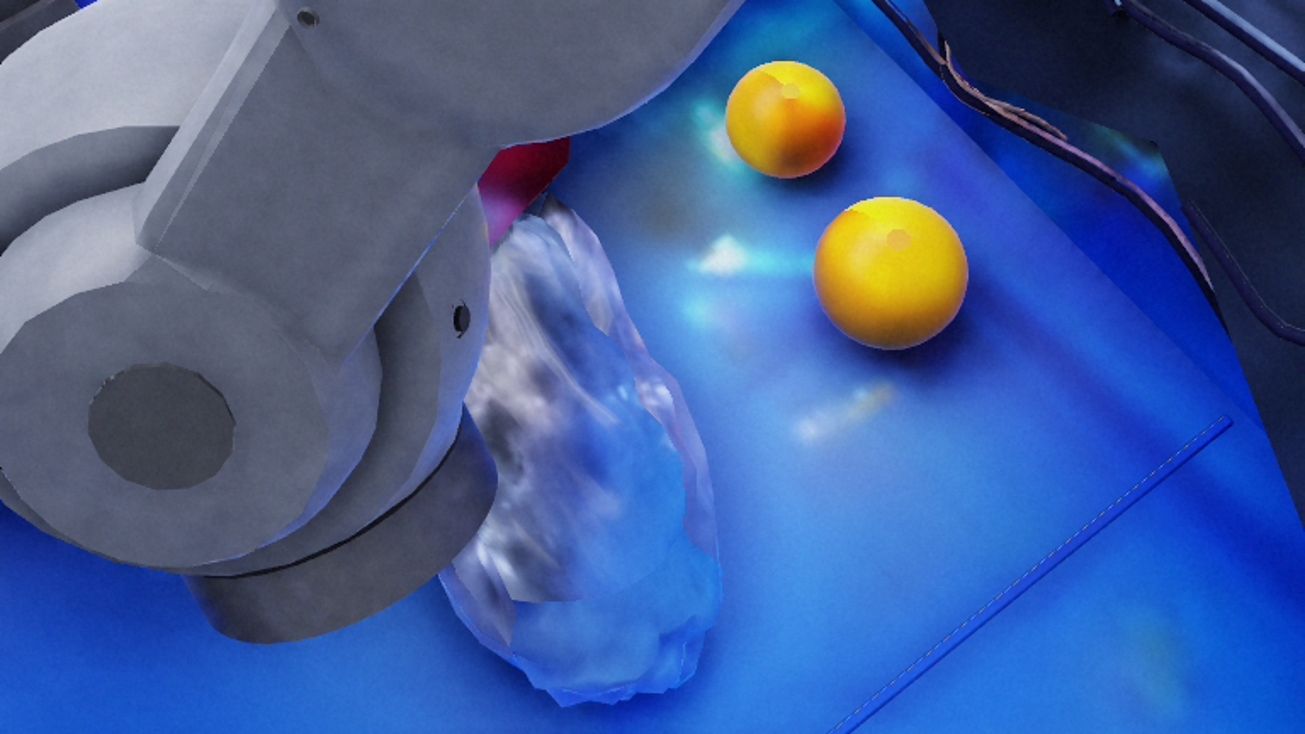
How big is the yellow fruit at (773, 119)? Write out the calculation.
Actual size ~ 4.0 cm
Edge pixels: (725, 119), (845, 119)
Size in pixels = 845 - 725 = 120 px
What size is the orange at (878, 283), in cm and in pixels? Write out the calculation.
Actual size ~ 4.9 cm
Edge pixels: (836, 326), (944, 218)
Size in pixels = sqrt((944 - 836)**2 + (326 - 218)**2) = 153 px
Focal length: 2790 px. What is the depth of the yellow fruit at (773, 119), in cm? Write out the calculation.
Distance = focal length * actual size / size in pixels = 2790 * 4.0 / 120 = 93.0 cm
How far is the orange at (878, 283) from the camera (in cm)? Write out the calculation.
Distance = focal length * actual size / size in pixels = 2790 * 4.9 / 153 = 89.4 cm
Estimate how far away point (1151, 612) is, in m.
0.87
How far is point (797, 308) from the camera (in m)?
0.91
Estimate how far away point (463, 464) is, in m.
0.47
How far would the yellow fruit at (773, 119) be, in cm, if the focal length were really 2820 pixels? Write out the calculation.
Distance = focal length * actual size / size in pixels = 2820 * 4.0 / 120 = 94.0 cm
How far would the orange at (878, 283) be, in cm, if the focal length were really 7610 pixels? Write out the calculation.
Distance = focal length * actual size / size in pixels = 7610 * 4.9 / 153 = 243.7 cm
